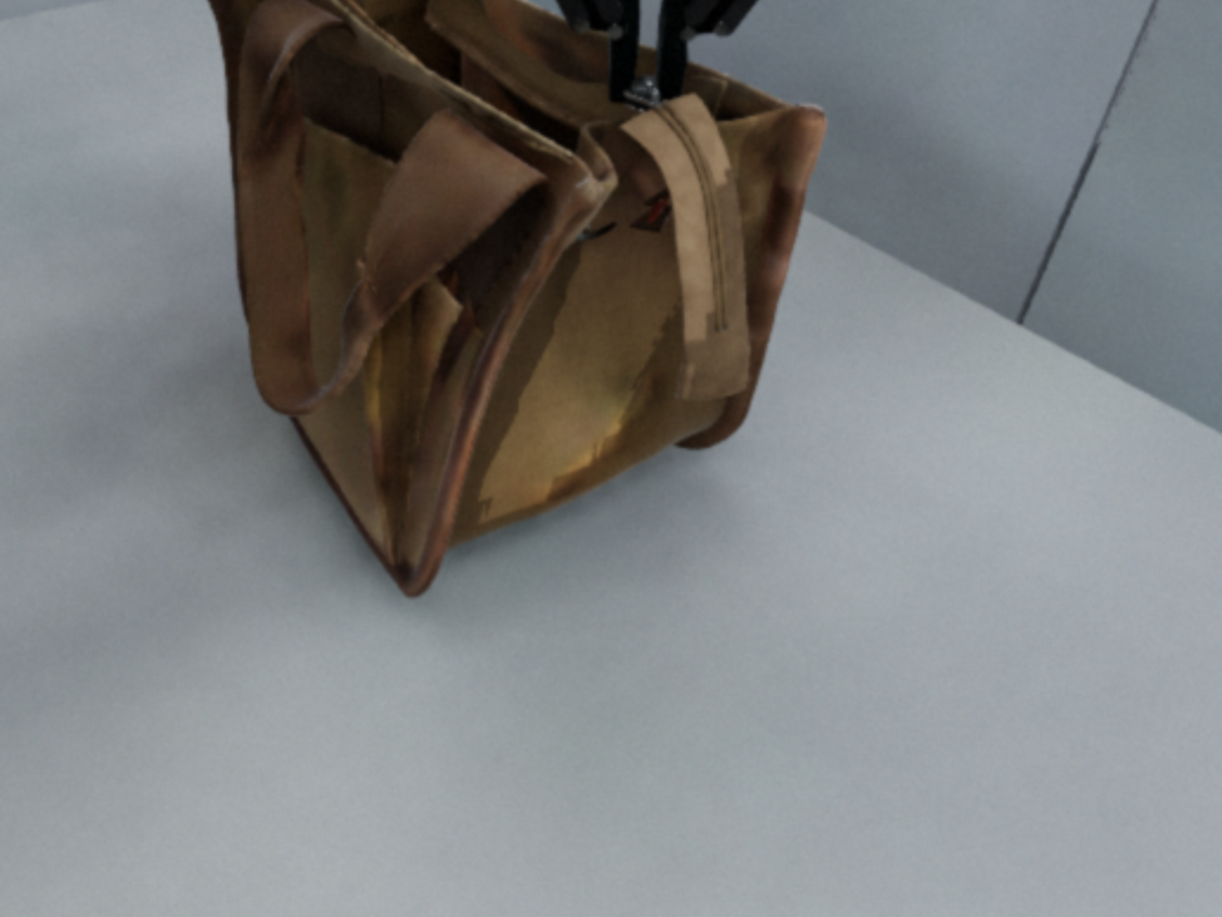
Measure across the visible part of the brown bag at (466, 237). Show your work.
Actual size ≈ 20.4 cm
Opposite edges: (237, 265), (804, 197)
Size in pixels = √((804 - 237)² + (265 - 197)²) = 571 px
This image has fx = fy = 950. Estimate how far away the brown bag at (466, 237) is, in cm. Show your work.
Depth = focal length × actual size / size in pixels = 950 × 20.4 / 571 = 33.9 cm
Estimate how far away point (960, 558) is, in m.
0.411
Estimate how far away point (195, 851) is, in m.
0.312
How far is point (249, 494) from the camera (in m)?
0.430
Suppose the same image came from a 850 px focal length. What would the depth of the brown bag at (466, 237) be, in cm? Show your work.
Depth = focal length × actual size / size in pixels = 850 × 20.4 / 571 = 30.4 cm
